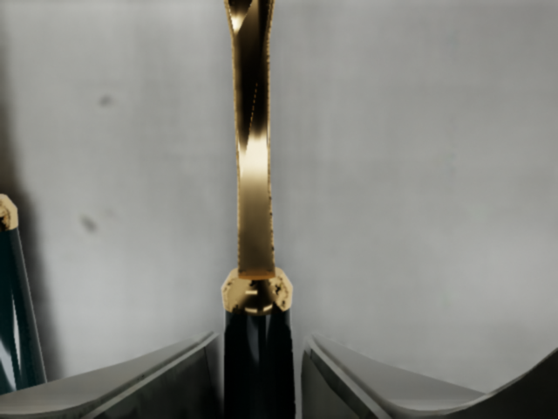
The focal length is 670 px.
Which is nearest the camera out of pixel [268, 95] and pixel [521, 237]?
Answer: pixel [268, 95]
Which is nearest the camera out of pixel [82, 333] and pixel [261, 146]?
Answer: pixel [261, 146]
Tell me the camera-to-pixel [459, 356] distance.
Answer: about 13.8 cm
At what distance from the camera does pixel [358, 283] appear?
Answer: about 13.3 cm
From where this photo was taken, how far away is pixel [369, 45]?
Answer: about 11.9 cm
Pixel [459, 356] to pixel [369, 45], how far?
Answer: about 6.6 cm
